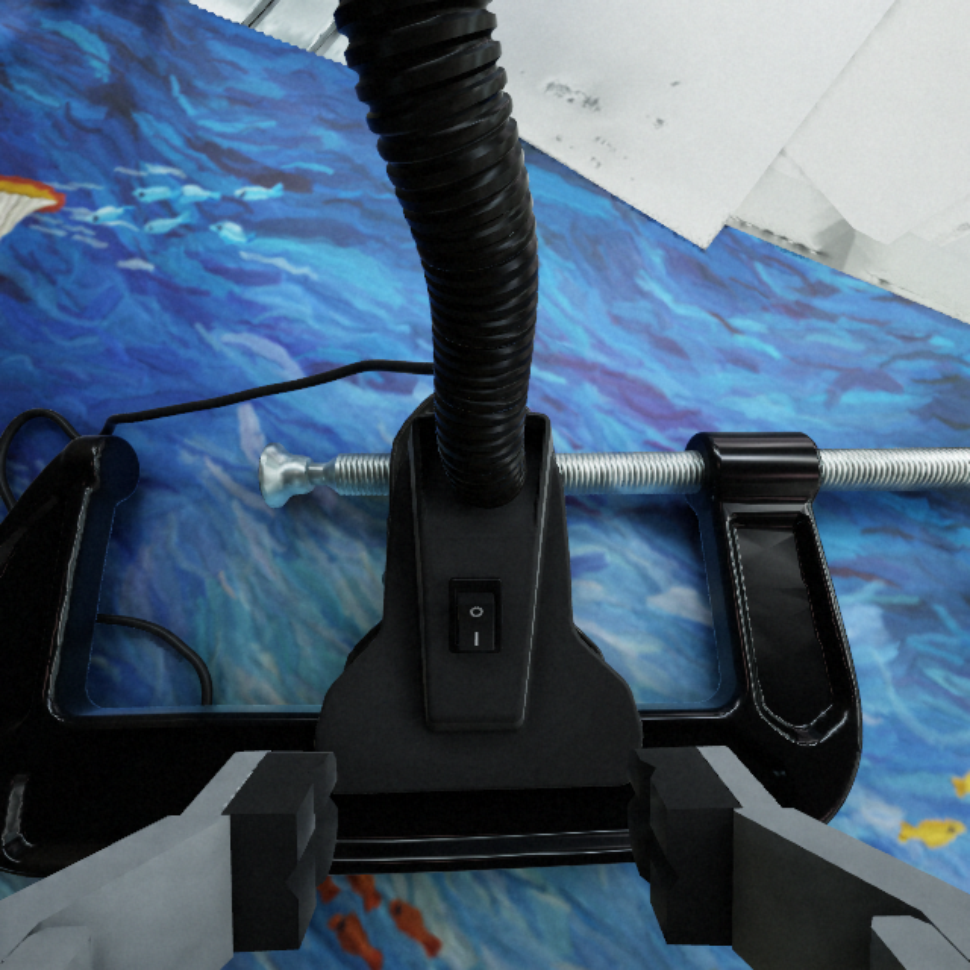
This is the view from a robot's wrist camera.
- tool tip to the black lamp power cord at <253, 393>, in tool frame
- Left by 81 millimetres, up by 78 millimetres, forward by 102 millimetres.
- Looking through the gripper camera, what's the vertical distance between the gripper's aim line and the desk lamp at <464, 597>?
- Up by 18 millimetres.
- Where's the point at <591, 594> relative to you, gripper frame, all three ways?
- Right by 42 millimetres, up by 2 millimetres, forward by 117 millimetres.
